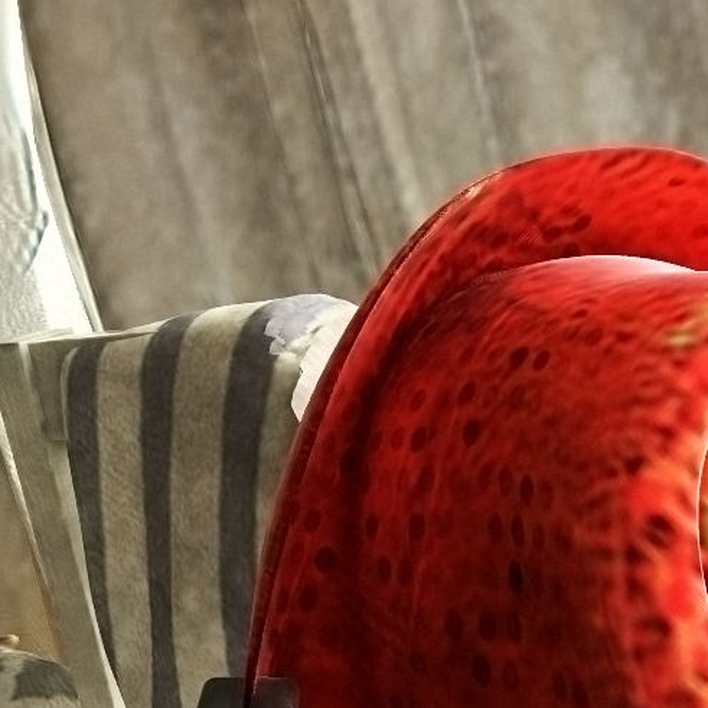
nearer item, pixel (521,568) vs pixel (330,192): Pixel (521,568)
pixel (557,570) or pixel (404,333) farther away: Pixel (404,333)
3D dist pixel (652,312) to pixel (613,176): 53 millimetres
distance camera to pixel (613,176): 174 millimetres
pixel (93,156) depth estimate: 891 millimetres
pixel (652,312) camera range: 130 millimetres
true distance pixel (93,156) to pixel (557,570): 860 millimetres
